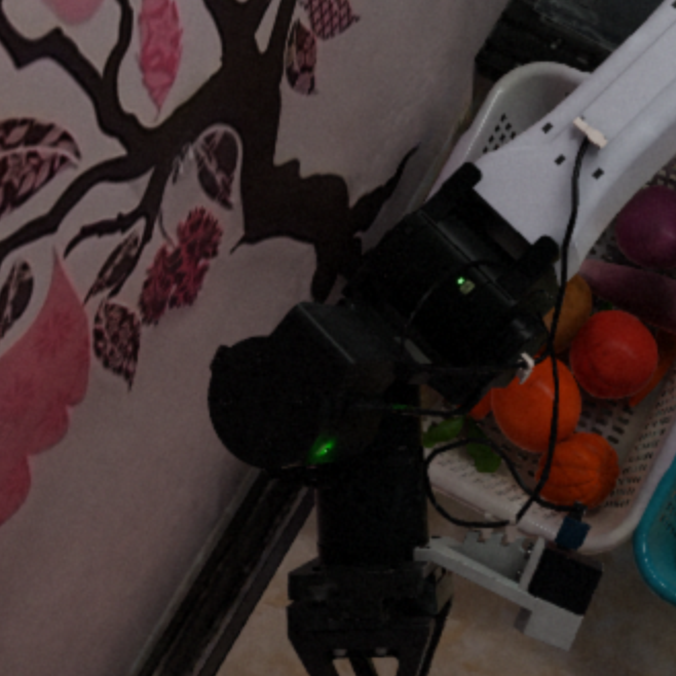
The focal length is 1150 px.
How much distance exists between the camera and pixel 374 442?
0.556 meters

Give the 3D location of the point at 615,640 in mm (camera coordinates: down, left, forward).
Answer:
(249, -228, 906)

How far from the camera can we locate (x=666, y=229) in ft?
3.007

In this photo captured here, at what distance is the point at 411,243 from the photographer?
548mm

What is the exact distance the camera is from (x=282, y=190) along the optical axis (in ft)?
2.854

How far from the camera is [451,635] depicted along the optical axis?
939mm

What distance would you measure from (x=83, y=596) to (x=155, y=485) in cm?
10.0

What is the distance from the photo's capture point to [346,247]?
1027 mm

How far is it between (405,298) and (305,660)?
0.179 meters

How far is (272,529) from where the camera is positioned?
1.040 meters

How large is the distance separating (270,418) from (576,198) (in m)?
0.171

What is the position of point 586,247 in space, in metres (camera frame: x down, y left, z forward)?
(-0.044, -0.123, 0.562)

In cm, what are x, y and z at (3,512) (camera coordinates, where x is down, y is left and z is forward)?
(11.1, 20.6, 74.2)

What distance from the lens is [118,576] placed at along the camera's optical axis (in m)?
0.931

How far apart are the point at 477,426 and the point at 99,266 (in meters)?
0.374

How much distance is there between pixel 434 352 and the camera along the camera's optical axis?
1.888 ft
